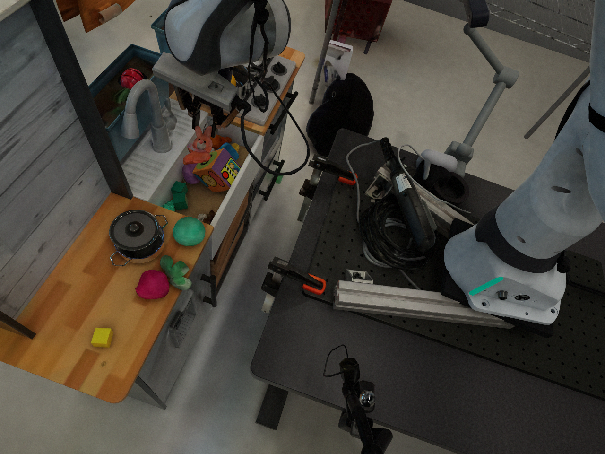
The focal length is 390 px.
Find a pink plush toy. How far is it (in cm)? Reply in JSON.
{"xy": [148, 281], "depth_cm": 75.5}
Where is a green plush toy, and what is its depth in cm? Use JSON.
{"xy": [195, 232], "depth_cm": 81.9}
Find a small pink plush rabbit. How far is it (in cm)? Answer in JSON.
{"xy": [203, 144], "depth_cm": 78.2}
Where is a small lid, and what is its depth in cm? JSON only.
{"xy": [140, 222], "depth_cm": 82.8}
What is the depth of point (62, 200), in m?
0.740
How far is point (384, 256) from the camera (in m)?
0.762
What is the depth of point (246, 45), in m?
0.529
